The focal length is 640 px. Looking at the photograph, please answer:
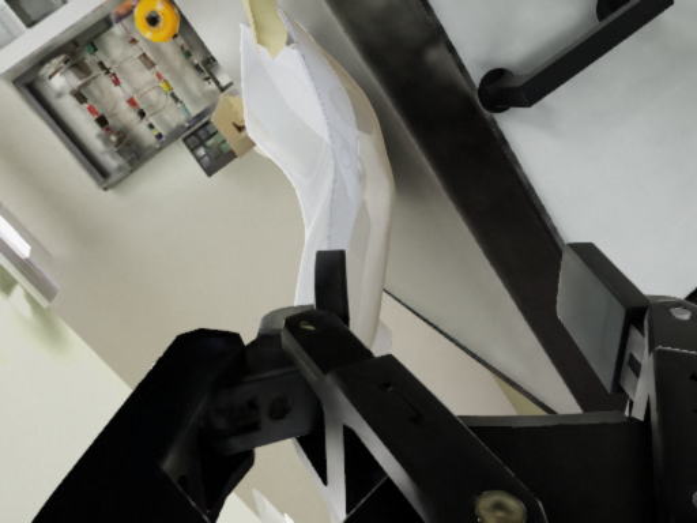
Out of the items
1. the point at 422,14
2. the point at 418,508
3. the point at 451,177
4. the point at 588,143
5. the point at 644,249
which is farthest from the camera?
the point at 644,249

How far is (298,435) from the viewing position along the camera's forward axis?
0.12 meters

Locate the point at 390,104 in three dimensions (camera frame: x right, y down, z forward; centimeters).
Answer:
(1.8, -7.0, 28.2)

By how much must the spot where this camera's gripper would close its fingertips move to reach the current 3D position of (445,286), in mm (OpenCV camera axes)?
(39, 14, 264)

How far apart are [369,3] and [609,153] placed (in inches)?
5.89

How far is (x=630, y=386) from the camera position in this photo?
0.13 m

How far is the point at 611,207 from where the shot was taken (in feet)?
1.11

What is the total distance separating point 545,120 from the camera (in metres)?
0.31

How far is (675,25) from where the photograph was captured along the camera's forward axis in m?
0.33

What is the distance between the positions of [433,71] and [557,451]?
0.22 m

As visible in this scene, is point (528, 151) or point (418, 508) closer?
point (418, 508)

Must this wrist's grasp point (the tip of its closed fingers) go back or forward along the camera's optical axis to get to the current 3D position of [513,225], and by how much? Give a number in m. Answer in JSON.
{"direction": "forward", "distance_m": 0.143}

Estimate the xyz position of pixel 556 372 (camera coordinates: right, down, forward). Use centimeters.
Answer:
(11.3, 6.1, 34.8)

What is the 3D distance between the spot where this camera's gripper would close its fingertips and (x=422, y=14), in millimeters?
153

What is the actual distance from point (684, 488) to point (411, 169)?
0.26 meters

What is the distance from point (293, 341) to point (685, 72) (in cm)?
30.7

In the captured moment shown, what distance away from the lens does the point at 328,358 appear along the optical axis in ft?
0.36

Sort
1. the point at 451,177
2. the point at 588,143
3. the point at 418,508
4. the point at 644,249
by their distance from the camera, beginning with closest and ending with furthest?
the point at 418,508, the point at 451,177, the point at 588,143, the point at 644,249

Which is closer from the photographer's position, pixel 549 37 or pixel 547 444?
pixel 547 444

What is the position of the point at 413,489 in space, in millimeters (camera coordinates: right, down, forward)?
(8, 28, 79)

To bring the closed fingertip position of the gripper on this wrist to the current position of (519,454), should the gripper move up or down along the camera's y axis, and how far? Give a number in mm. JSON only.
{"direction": "down", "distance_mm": 24}

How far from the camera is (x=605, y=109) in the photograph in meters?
0.32

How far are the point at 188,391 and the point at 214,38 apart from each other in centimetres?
50.4

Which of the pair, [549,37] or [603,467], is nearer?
[603,467]

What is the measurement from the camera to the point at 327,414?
0.10 m

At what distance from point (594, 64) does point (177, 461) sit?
0.968 feet

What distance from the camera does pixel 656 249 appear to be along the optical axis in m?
0.35
